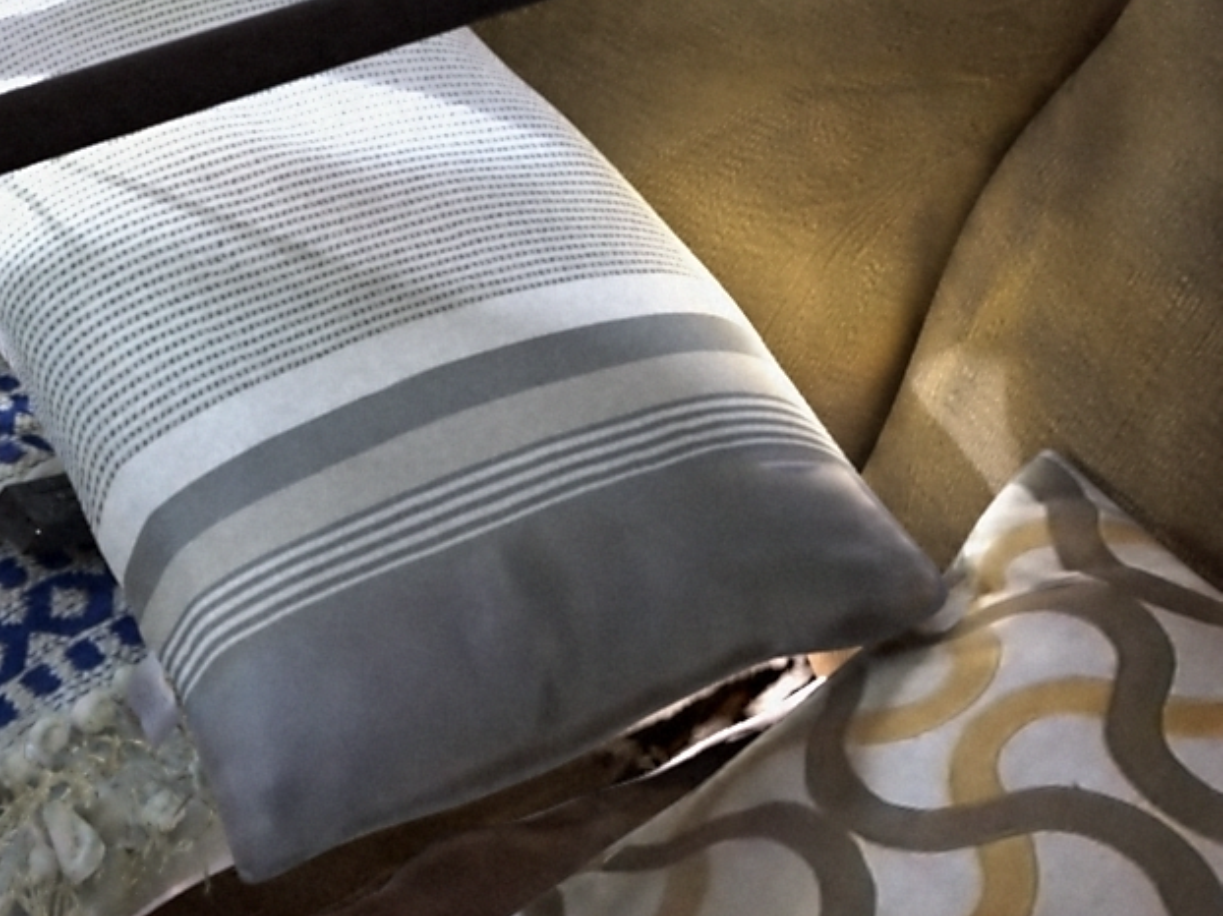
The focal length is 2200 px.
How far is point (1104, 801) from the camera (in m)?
0.849
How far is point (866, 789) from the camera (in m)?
0.892
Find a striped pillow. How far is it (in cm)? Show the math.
Pixel: (457, 329)
Endpoints: (96, 539), (725, 293)
Apparent span = √((725 − 96)² + (539 − 293)²) = 675 px
Physical span ≈ 30.7 cm
Depth = focal length × physical span / apparent span = 2200 × 30.7 / 675 = 100.1 cm
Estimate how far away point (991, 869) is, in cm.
84.1
